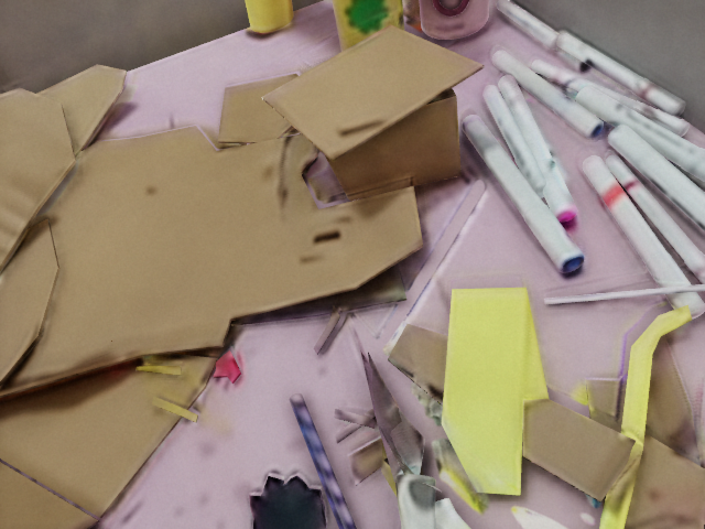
The large cardboard sheet at column 163, row 214 lies at roughly 16.1 inches from the camera.
The cardboard scraps at column 595, row 467 lies at roughly 9.7 inches from the camera.
The small brown cardboard box at column 377, row 116 lies at roughly 12.9 inches from the camera.
The white marker at column 522, row 118 lies at roughly 15.5 inches from the camera.
The yellow paper strips at column 503, row 352 lies at roughly 11.4 inches from the camera.
Pixel column 476, row 439 lies at roughly 10.5 inches from the camera.
